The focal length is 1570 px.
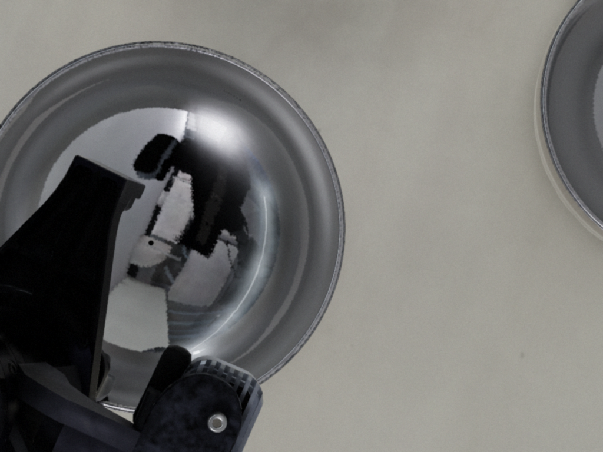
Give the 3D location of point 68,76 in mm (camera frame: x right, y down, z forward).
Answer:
(-87, -56, 588)

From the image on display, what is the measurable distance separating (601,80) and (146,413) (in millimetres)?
344

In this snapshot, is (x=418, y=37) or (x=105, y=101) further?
(x=418, y=37)

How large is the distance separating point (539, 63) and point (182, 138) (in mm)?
191

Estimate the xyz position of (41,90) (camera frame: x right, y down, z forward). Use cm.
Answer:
(-9.7, -5.0, 58.2)

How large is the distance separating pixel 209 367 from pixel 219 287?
0.182 m

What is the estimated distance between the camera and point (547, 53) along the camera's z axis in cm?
66.4

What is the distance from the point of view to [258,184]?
0.635 metres

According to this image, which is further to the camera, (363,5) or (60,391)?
(363,5)

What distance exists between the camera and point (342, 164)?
71.5cm

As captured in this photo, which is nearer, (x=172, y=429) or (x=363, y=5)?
(x=172, y=429)

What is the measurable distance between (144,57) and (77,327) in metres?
0.133

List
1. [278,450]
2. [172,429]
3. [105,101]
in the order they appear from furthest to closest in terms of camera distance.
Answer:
[278,450], [105,101], [172,429]

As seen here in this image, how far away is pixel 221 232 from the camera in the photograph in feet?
2.099

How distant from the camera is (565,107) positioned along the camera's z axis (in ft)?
2.318

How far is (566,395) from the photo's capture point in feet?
2.325

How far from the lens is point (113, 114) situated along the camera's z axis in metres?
0.626

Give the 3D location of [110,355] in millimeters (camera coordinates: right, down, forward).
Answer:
(-76, 51, 619)

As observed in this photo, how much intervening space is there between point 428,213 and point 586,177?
7.3cm

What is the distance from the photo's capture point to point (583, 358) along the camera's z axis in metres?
0.712

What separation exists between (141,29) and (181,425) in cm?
30.5

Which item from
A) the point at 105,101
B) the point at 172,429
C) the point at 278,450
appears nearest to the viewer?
the point at 172,429

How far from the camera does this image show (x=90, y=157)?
0.630 m
